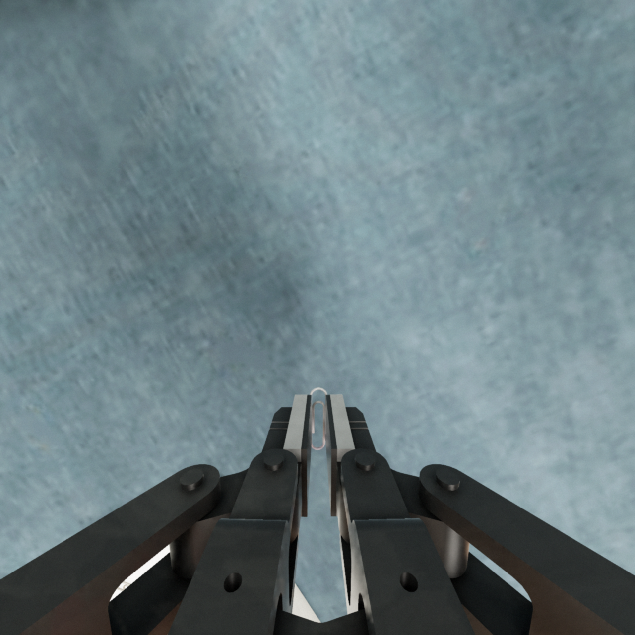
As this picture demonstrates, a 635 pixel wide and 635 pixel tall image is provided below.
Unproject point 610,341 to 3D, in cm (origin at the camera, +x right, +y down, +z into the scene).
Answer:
(18.1, 1.5, 16.8)

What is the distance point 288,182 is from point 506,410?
19.6 centimetres

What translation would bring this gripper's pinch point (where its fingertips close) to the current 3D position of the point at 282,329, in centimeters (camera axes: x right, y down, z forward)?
(-2.2, -3.5, 6.0)

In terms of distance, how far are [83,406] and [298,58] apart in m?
0.243

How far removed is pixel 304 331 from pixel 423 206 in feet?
0.326

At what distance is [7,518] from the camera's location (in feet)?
0.642

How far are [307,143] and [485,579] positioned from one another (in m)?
0.181

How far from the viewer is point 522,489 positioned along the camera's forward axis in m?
0.189

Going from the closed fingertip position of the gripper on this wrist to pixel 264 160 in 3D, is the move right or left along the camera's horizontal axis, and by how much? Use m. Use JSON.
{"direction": "left", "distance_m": 0.030}

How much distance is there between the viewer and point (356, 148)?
0.148 meters

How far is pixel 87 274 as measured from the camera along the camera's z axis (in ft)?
0.530

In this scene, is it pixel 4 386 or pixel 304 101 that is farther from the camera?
pixel 4 386

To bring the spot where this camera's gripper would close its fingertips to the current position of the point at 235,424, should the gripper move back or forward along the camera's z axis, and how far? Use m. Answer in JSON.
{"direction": "forward", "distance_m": 0.073}

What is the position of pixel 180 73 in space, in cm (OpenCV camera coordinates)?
(-7.1, -12.7, 14.1)

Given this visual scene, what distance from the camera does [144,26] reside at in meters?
0.137

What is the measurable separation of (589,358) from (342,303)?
15.9cm

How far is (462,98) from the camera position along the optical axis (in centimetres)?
14.3

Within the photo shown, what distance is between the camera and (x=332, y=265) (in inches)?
6.29

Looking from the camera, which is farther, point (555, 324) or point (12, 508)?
point (12, 508)

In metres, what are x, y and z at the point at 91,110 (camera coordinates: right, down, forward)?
(-0.121, -0.110, 0.145)

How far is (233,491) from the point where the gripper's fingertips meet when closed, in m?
0.046

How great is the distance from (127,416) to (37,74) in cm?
19.7

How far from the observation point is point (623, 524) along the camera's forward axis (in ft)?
0.635

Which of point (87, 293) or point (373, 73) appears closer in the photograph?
point (373, 73)

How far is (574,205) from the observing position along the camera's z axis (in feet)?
0.500
